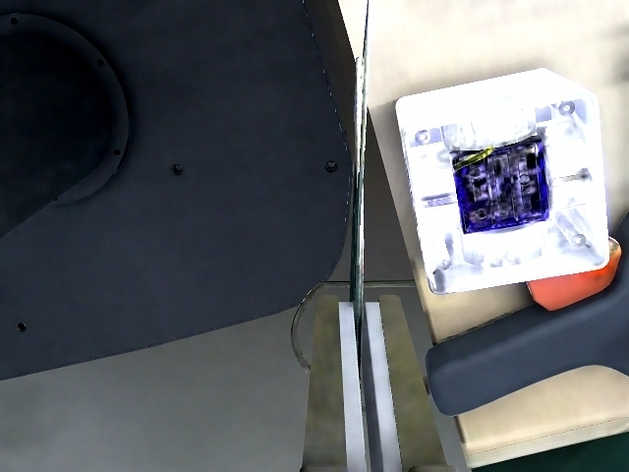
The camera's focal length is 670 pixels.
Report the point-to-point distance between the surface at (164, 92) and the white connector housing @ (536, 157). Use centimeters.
The estimated distance from the white connector housing @ (536, 157) to the surface at (164, 92) is 47.1 cm.
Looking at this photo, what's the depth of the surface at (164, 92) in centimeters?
The camera's distance to the surface at (164, 92) comes out to 67.1 cm.
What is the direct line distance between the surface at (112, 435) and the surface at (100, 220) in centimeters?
Between the surface at (112, 435) and the surface at (100, 220), the distance is 76.5 cm.
